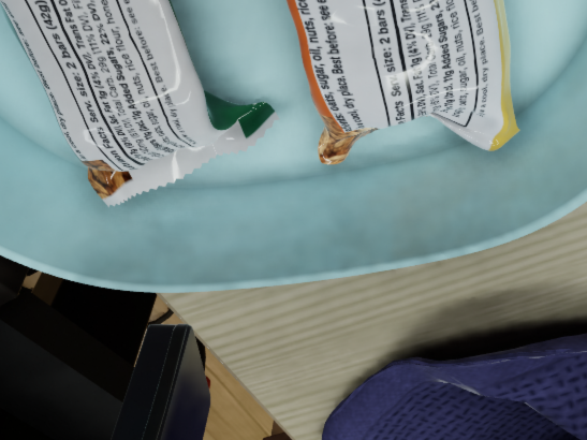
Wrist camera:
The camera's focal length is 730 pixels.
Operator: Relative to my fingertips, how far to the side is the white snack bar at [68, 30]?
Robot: Left by 6.3 cm
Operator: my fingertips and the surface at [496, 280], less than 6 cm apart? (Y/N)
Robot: N
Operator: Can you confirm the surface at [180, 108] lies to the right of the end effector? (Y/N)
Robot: N
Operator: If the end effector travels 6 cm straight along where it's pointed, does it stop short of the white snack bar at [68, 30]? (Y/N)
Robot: N
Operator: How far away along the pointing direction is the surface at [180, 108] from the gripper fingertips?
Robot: 4.3 cm
